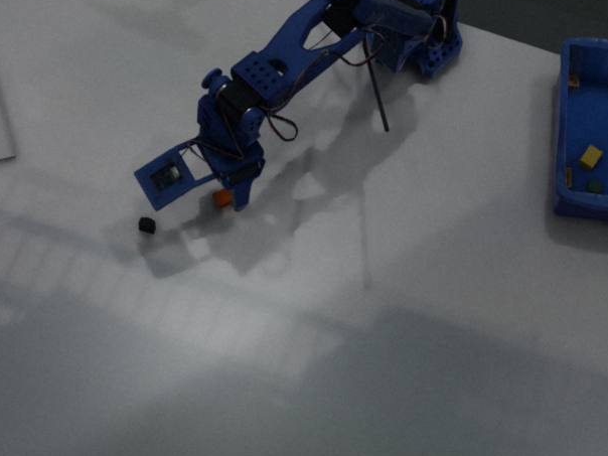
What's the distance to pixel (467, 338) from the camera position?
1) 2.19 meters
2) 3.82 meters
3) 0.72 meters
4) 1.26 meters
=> 4
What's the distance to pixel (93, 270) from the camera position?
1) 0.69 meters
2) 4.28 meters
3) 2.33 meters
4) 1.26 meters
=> 4
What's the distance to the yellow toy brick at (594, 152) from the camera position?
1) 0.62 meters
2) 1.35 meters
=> 2
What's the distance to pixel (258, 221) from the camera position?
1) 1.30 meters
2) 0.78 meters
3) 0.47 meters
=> 1
